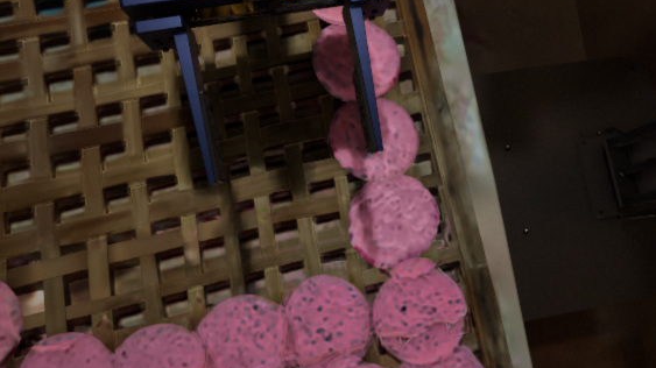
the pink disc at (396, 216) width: 8.4 cm
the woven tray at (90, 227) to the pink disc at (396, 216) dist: 26.1 cm
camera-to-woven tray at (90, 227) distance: 44.3 cm
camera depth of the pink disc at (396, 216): 46.7 cm
